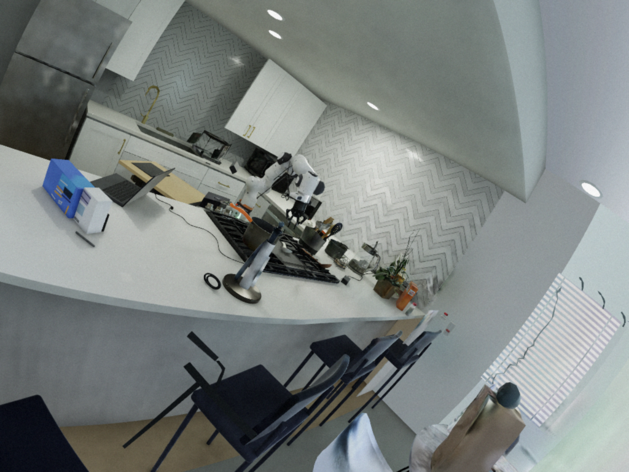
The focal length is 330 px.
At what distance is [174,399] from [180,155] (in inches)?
91.50

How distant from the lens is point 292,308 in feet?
4.584

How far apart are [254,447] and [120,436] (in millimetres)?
820

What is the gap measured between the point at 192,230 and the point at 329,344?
100.9 centimetres

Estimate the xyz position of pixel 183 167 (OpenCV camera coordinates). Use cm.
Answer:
(-130.1, -68.3, 303.5)

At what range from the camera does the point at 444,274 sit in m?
2.781

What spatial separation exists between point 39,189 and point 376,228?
2.910 metres

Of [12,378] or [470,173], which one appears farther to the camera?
[470,173]

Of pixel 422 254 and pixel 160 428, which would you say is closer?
pixel 160 428

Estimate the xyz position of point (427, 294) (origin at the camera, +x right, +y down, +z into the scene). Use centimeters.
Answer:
(103.1, 53.1, 284.0)

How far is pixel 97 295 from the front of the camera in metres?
0.733

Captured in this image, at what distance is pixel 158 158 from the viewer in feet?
9.187

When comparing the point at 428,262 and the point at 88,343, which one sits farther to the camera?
the point at 428,262

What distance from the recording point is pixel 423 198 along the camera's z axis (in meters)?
3.050

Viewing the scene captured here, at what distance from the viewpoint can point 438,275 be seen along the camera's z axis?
9.236ft

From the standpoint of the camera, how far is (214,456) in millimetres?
1386

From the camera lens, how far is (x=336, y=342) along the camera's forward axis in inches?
75.77

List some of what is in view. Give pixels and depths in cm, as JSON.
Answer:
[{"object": "white carton", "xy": [96, 211], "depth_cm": 90.0}, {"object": "blue box", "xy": [63, 194], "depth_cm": 89.9}, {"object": "open laptop", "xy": [120, 189], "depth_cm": 132.7}, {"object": "bar stool", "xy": [277, 408], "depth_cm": 79.1}]
